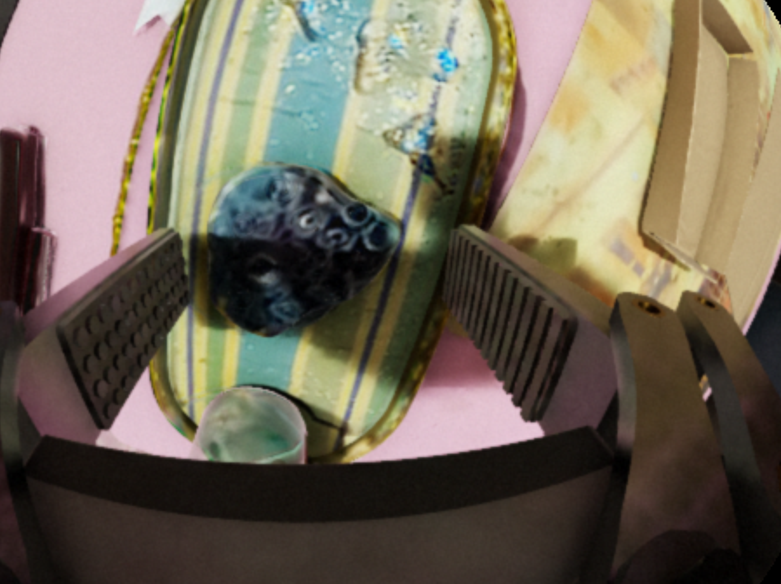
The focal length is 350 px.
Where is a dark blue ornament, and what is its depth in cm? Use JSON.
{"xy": [317, 237], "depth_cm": 10.3}
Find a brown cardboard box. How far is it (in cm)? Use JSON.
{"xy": [700, 124], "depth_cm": 10.0}
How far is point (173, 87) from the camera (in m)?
0.089
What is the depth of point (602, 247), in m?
0.130
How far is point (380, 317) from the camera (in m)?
0.133
